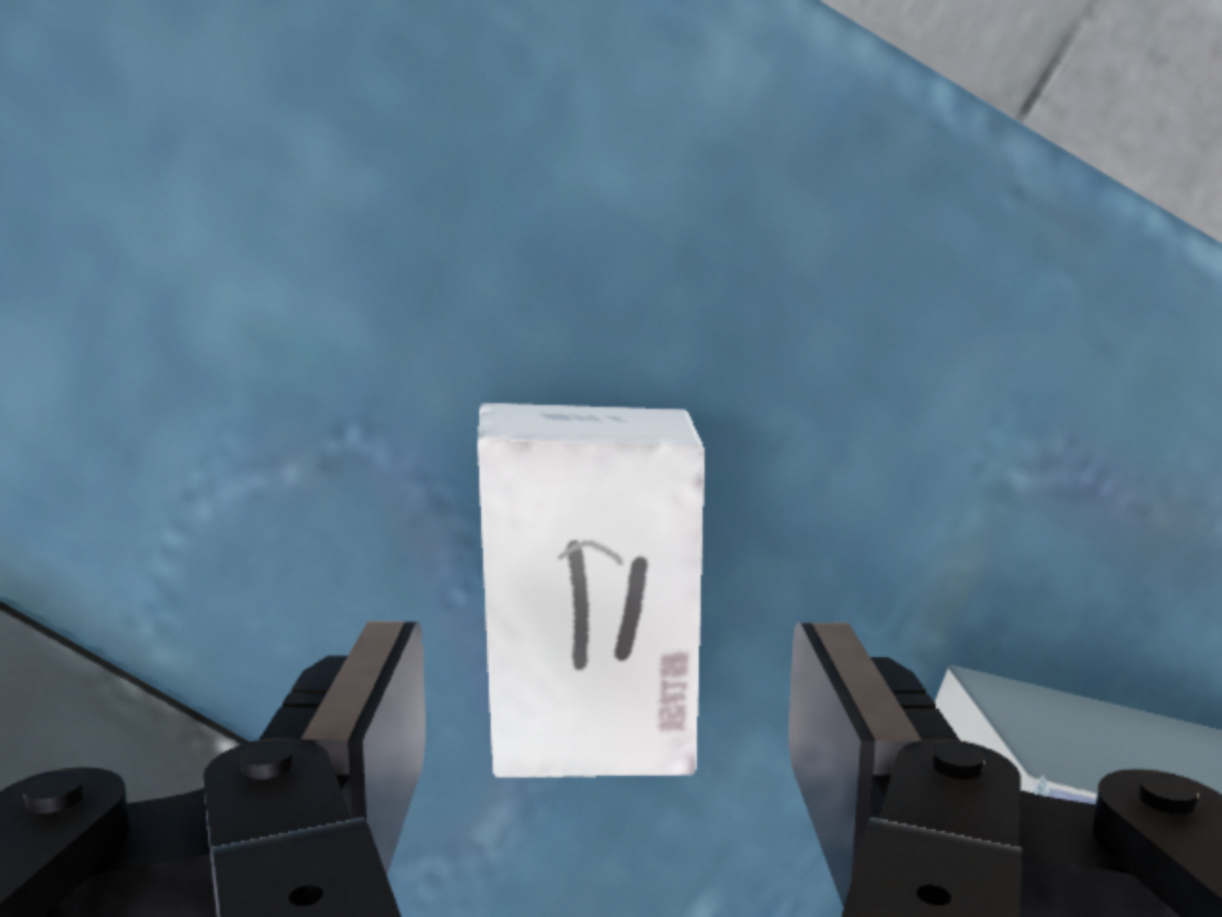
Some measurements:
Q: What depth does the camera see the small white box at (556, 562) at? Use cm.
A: That's 18.1cm.
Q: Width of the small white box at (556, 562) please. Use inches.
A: My estimate is 1.4in.
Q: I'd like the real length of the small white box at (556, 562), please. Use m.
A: About 0.063m, I think.
